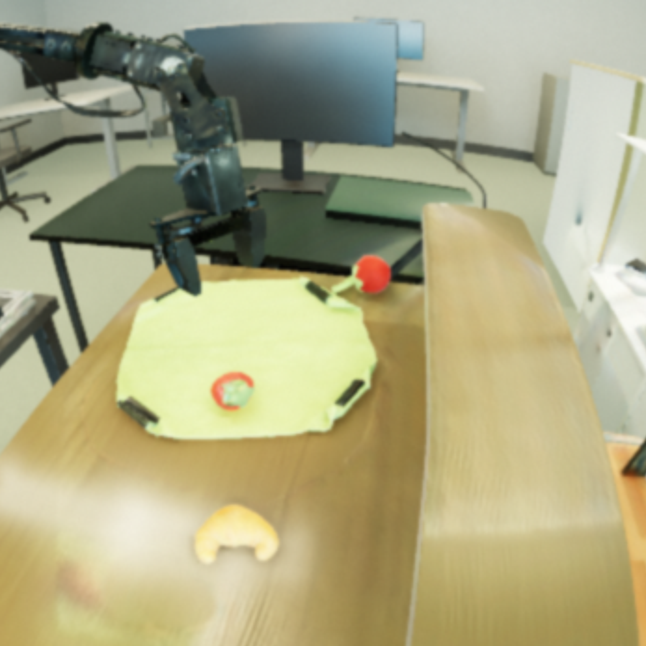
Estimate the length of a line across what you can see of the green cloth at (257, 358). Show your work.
True span ≈ 29.5 cm
Opposite edges: (121, 362), (375, 355)
Span in the image = √((375 - 121)² + (362 - 355)²) = 254 px
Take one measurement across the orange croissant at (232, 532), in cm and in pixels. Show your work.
True span ≈ 6.1 cm
Opposite edges: (195, 535), (275, 530)
Span in the image = √((275 - 195)² + (535 - 530)²) = 80 px
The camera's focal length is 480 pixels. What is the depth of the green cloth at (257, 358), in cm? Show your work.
Depth = focal length × true span / span in the image = 480 × 29.5 / 254 = 55.7 cm
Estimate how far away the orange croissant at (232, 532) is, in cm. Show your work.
Depth = focal length × true span / span in the image = 480 × 6.1 / 80 = 36.6 cm
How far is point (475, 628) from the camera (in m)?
0.17
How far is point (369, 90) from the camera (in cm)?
107.1
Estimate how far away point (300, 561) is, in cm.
34.2
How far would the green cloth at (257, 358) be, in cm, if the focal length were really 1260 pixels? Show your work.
Depth = focal length × true span / span in the image = 1260 × 29.5 / 254 = 146.3 cm
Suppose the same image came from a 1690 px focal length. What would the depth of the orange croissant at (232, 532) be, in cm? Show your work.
Depth = focal length × true span / span in the image = 1690 × 6.1 / 80 = 128.9 cm
